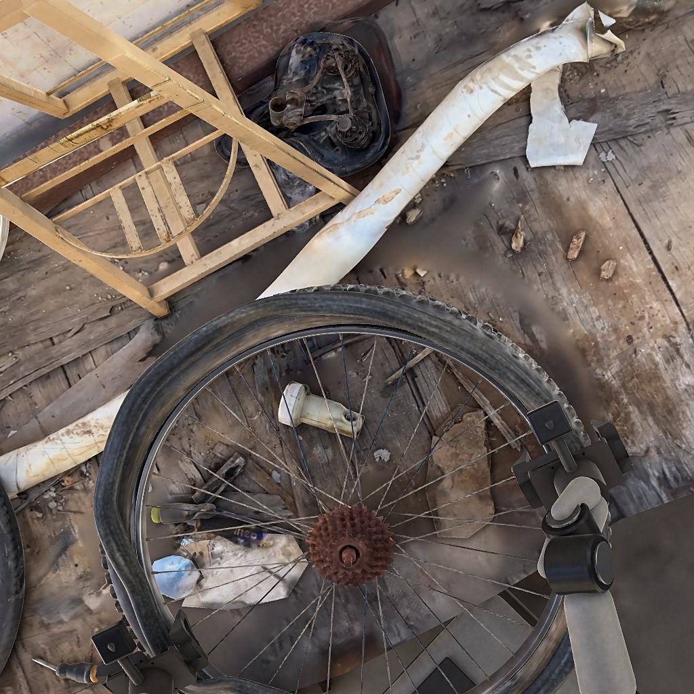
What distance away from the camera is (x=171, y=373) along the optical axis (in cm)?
151.7

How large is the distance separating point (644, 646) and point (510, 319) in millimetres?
928

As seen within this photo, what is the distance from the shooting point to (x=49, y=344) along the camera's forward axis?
1.837 meters

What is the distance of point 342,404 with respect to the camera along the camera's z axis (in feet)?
5.607

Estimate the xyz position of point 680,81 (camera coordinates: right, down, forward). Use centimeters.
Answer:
(45.7, -36.3, 163.5)

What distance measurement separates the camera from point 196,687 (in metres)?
1.614

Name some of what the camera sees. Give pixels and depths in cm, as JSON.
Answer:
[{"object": "bicycle wheel", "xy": [358, 542], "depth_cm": 152.5}, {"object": "black bicycle tire", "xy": [118, 539], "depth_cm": 157.0}, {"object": "white scrap", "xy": [545, 148], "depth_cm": 166.9}, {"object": "white wrapped pipe", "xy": [533, 55], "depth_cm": 156.0}]

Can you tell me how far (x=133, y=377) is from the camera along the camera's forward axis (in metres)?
1.792

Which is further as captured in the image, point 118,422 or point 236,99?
point 236,99

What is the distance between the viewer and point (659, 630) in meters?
2.269

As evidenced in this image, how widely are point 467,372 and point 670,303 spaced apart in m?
0.288

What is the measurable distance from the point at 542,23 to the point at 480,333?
0.497 m

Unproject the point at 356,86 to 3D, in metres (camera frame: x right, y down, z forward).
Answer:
(0.013, -0.376, 1.725)

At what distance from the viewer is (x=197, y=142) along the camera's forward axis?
1.367 metres

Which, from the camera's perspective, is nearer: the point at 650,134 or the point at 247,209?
the point at 650,134

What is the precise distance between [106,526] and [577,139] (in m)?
0.828

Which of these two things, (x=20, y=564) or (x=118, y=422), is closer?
(x=118, y=422)

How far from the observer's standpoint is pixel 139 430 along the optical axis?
154.6 cm
